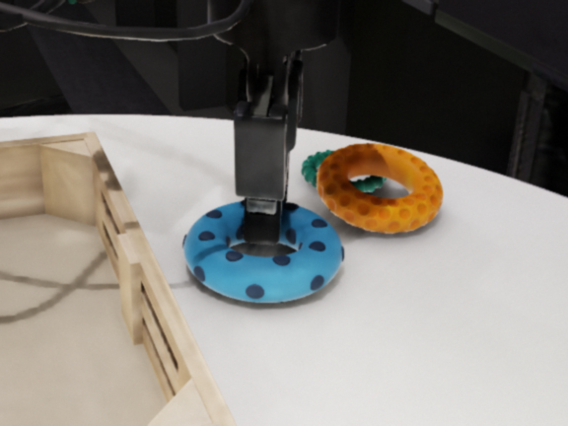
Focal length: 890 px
Looking at this photo, what's the depth of the spot at pixel (137, 264)? I need it in m. Roughly is fine. Tell me briefly.
=> Looks like 0.45 m.
Looking at this photo, what's the depth of the blue ring seen at (242, 275)? I need it in m. Roughly is fine. Tell me briefly.
=> Looks like 0.50 m.
Looking at this photo, what's the depth of the orange ring seen at (424, 180)? I need it in m. Roughly is fine. Tell me briefly.
=> Looks like 0.61 m.
Looking at this photo, what's the depth of the spot at pixel (14, 175)? I need it in m. Roughly is fine. Tell me briefly.
=> Looks like 0.57 m.
Looking at this photo, what's the depth of the spot at pixel (22, 286)? I need it in m. Roughly is fine. Tell me briefly.
=> Looks like 0.52 m.
Looking at this photo, what's the depth of the spot at pixel (110, 243)? I need it in m. Roughly is fine. Tell me briefly.
=> Looks like 0.54 m.
Please tell me the depth of the spot at pixel (415, 294) as seen from the camera. I need it in m. Roughly is fine. Tell me briefly.
=> About 0.53 m from the camera.
